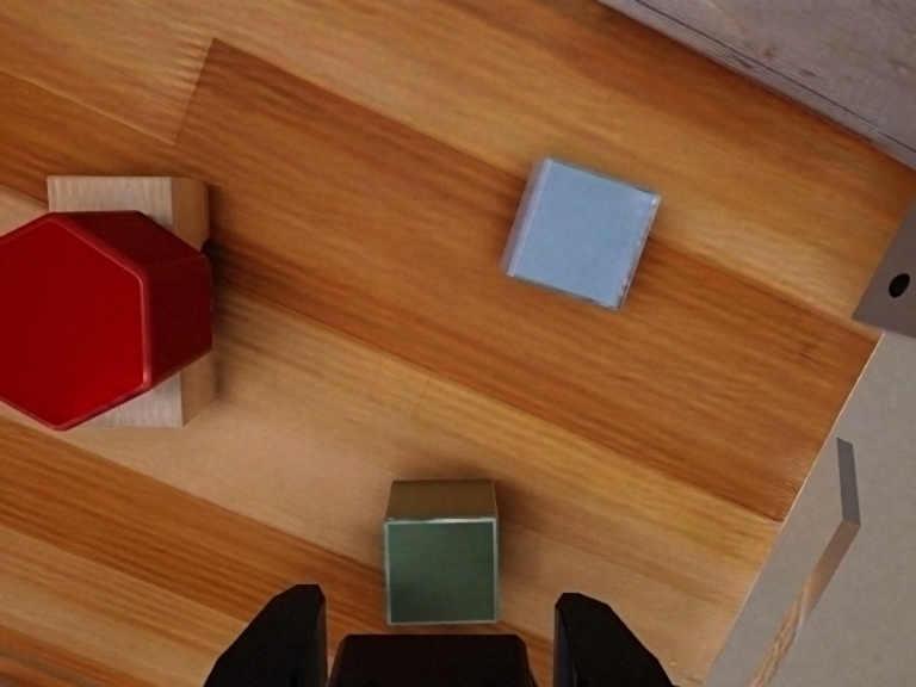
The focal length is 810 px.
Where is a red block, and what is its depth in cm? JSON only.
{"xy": [85, 320], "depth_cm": 15.3}
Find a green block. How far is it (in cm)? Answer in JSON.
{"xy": [420, 524], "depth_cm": 20.5}
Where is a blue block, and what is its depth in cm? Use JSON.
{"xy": [581, 209], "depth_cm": 19.2}
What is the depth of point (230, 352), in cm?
22.7
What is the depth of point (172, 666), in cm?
24.4
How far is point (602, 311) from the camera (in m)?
0.226
